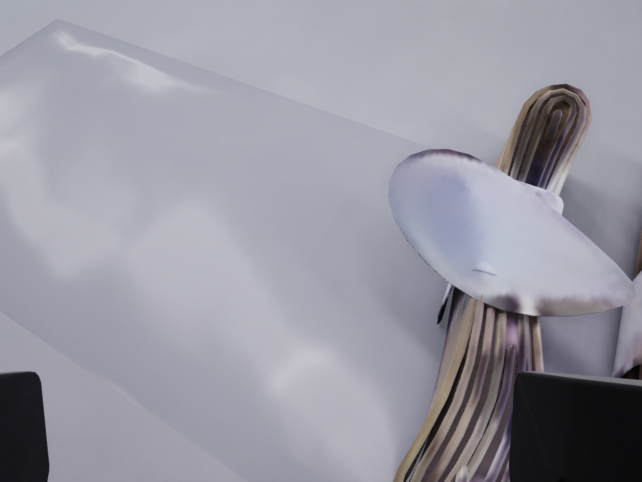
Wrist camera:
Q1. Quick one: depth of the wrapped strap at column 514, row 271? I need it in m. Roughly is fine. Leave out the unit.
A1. 0.20

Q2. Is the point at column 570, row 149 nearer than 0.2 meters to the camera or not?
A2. no

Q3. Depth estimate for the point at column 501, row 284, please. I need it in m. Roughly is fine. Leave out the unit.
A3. 0.20

